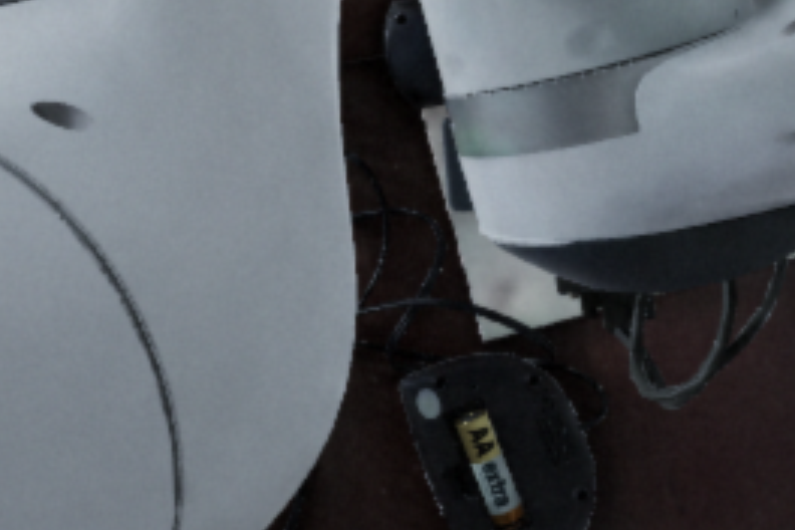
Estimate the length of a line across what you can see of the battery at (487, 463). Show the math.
Actual size ≈ 5.2 cm
Edges: (468, 413), (511, 523)
Size in pixels = √((511 - 468)² + (523 - 413)²) = 118 px
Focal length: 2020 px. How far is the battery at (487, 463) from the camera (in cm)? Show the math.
Depth = focal length · actual size / size in pixels = 2020 · 5.2 / 118 = 89.0 cm
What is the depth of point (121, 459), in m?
0.350
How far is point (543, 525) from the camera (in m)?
0.870
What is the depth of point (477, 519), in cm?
86.2
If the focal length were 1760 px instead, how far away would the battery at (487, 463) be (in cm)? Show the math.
Depth = focal length · actual size / size in pixels = 1760 · 5.2 / 118 = 77.6 cm
